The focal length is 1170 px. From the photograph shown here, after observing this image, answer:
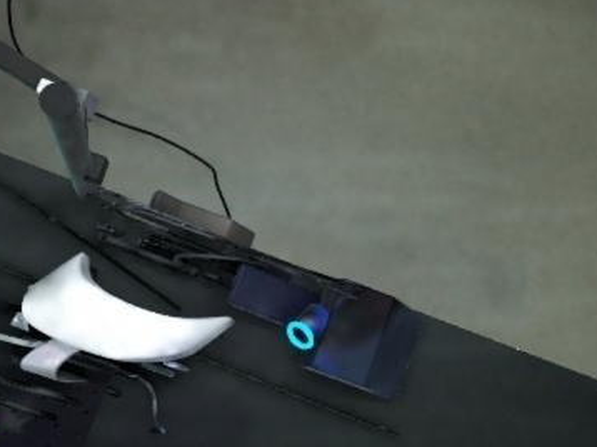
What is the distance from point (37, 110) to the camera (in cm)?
235.3

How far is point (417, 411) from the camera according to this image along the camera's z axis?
1439mm

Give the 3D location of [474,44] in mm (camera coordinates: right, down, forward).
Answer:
(379, -386, 2495)

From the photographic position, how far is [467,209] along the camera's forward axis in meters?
2.46

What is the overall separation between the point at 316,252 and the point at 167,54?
1.655 feet

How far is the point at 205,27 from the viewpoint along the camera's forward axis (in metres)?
2.42

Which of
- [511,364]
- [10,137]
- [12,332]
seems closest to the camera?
[12,332]

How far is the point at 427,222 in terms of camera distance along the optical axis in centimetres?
244.7

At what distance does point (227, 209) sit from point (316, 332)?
1.08 metres

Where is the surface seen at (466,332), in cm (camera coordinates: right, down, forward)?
(21.1, 13.7, 145.8)

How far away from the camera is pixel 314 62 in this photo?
2.44 metres

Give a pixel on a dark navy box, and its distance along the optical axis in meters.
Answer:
[275,294], 1.356 meters

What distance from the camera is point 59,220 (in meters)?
1.39

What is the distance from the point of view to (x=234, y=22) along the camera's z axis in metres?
2.42

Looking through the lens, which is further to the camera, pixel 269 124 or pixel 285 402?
pixel 269 124

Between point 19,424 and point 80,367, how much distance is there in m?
0.09

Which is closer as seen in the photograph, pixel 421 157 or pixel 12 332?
pixel 12 332

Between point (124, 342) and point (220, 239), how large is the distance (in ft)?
0.69

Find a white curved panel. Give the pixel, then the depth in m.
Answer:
[85,324], 1.237 m
